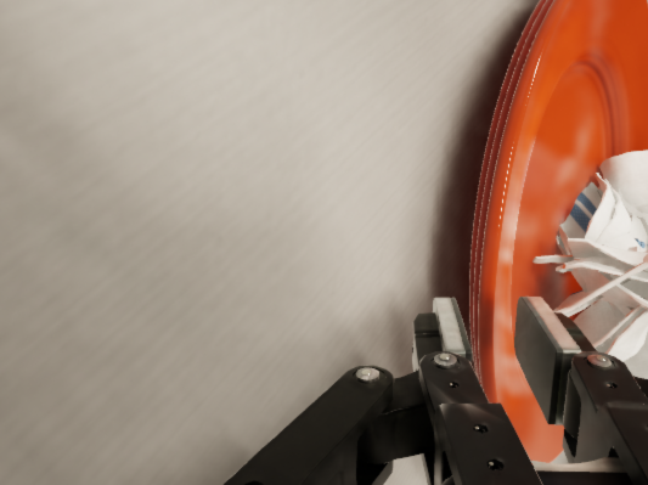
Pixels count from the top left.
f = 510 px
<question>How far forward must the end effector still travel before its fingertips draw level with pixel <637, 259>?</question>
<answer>Along the gripper's pointing direction, pixel <637, 259> lies ahead of the fingertips by 7.0 centimeters.</answer>
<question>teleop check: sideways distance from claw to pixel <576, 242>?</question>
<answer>Measured sideways from the fingers, the position of pixel <576, 242> is 5.7 centimeters to the right.</answer>
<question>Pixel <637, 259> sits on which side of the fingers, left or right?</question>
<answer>To reach pixel <637, 259>, the hand has to go right.</answer>
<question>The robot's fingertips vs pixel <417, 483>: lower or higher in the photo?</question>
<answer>In the photo, the robot's fingertips appear higher than pixel <417, 483>.</answer>
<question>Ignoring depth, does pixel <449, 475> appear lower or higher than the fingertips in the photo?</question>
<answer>Pixel <449, 475> is lower in the photo.</answer>
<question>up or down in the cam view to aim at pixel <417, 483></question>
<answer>For the jaws to point directly at pixel <417, 483>, the camera frame direction is down.</answer>
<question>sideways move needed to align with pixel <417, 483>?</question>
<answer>Taken left-right from the claw, pixel <417, 483> is located 1.5 centimeters to the left.</answer>
